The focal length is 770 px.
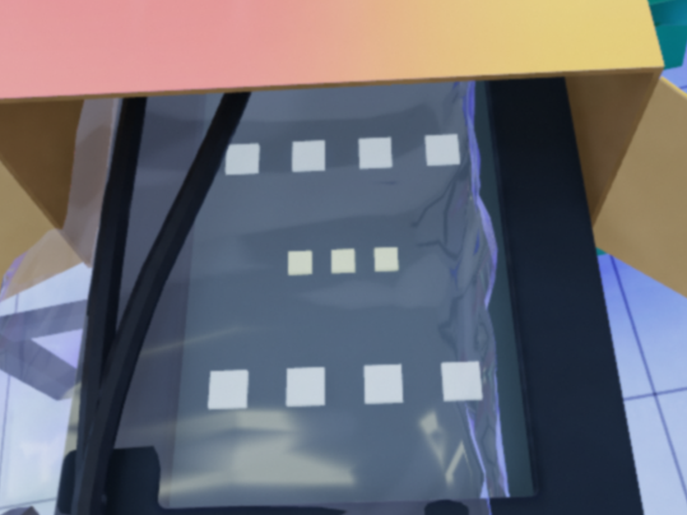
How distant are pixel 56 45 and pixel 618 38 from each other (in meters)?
0.061

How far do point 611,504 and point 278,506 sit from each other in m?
0.038

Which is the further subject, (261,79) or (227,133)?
(227,133)

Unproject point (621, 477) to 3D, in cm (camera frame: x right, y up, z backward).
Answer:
(3.2, -2.5, -8.7)

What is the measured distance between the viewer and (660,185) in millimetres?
92

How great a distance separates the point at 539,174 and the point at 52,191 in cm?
6.7

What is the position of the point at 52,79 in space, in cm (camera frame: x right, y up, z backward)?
(-3.1, 1.9, -8.3)

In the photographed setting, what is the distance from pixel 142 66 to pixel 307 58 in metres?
0.018

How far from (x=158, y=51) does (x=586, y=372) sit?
6.2 cm

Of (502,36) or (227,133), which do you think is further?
(227,133)

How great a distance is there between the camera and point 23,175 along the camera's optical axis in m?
0.097

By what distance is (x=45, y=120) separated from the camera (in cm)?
10.4

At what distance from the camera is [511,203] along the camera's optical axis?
0.343 feet

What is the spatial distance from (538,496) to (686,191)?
4.0 cm

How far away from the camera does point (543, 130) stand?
10.9cm

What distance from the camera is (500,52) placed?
8.1 centimetres

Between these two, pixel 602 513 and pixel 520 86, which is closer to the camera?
pixel 602 513

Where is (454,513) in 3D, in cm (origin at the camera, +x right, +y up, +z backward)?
(1.3, -2.9, -8.7)

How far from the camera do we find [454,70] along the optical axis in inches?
3.15

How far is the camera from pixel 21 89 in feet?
0.271

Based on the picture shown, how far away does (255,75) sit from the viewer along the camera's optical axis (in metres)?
0.081
